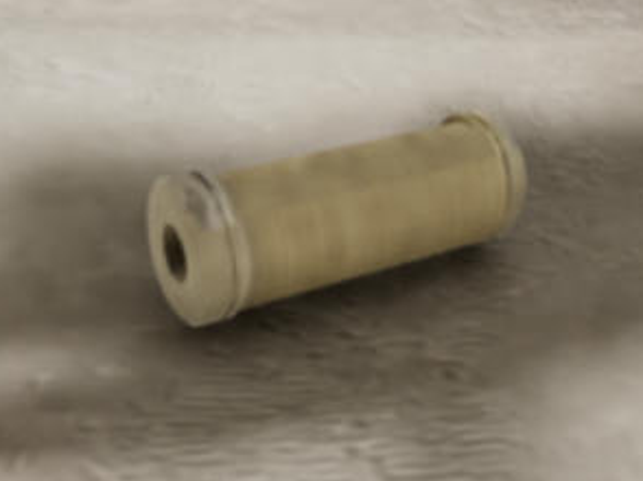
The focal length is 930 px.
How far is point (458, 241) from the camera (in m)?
0.129
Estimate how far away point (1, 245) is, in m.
0.132
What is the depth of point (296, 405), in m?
0.107
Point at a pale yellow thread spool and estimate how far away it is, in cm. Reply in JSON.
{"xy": [364, 200], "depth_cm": 11.7}
